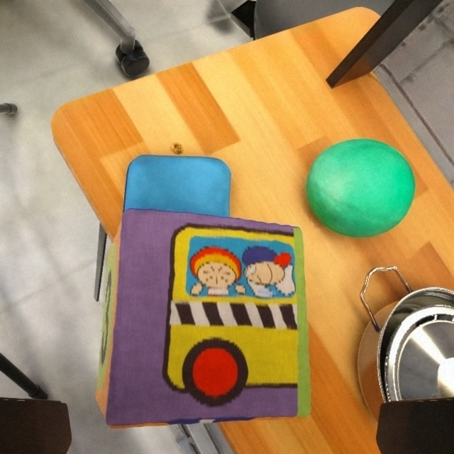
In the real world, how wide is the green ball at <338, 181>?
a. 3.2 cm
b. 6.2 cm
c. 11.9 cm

b.

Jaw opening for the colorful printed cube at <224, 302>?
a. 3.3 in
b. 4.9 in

a.

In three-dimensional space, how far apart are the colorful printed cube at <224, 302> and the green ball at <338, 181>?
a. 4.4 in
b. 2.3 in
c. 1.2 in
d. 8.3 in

a.

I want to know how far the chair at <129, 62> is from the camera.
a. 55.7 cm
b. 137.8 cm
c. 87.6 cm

c.

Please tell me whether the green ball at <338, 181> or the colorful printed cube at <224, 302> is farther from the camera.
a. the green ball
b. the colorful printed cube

a.

